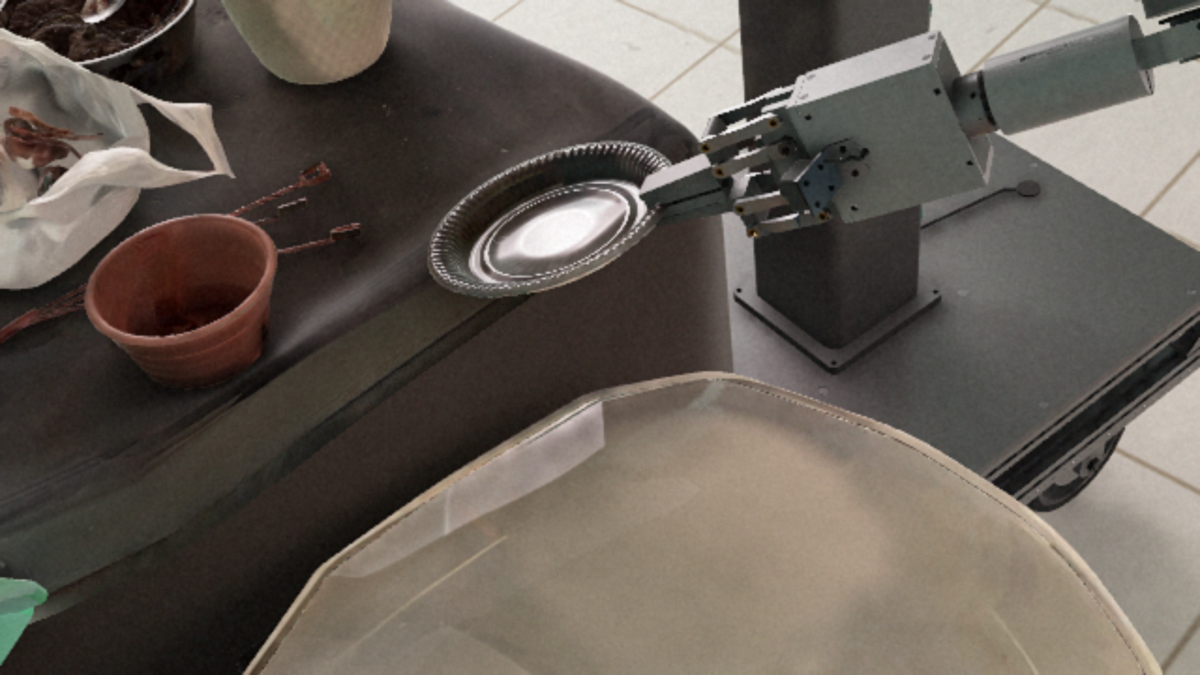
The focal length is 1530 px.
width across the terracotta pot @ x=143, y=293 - 12.6 centimeters
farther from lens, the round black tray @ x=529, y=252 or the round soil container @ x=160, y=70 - the round soil container
